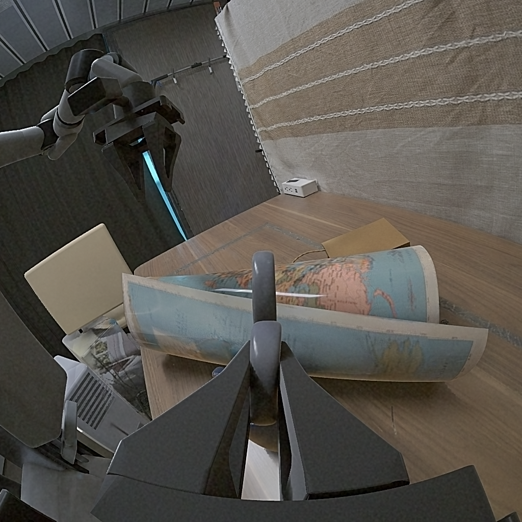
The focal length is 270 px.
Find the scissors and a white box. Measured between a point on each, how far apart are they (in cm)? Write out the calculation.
Scissors: at (264, 403), depth: about 8.3 cm
White box: at (299, 188), depth: about 93.8 cm
Offset in the image plane: about 34.2 cm
Depth offset = 93.8 - 8.3 = 85.5 cm
Total distance = sqrt(offset in the image plane^2 + depth offset^2) = sqrt(34.2^2 + 85.5^2) = 92.1 cm
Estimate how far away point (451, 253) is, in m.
0.438
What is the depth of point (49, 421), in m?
0.258
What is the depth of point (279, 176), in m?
1.119
